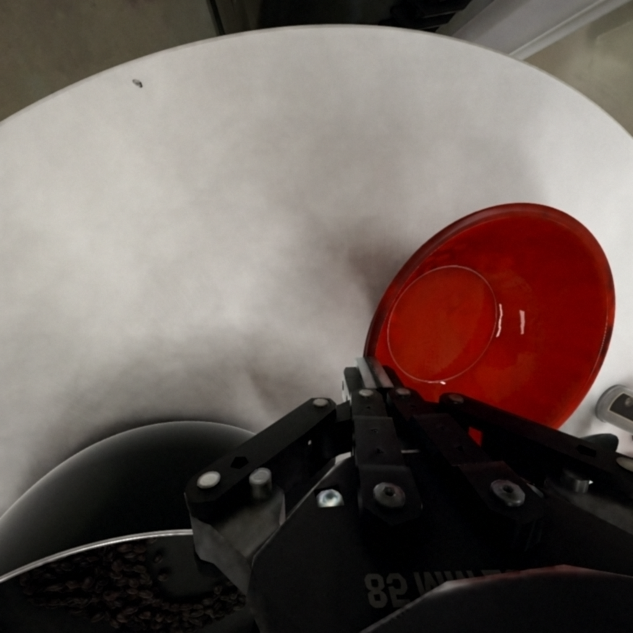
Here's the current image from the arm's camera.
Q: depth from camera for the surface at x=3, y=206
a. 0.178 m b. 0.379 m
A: a
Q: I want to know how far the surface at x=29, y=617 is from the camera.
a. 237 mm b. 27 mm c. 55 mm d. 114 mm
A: a
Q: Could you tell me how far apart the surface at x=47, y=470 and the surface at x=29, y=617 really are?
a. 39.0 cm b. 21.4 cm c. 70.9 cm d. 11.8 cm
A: d
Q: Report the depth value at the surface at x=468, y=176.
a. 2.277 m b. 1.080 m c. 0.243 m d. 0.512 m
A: c
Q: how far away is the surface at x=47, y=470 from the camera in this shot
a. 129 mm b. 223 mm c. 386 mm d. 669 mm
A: b
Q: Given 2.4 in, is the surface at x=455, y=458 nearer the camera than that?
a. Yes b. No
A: b
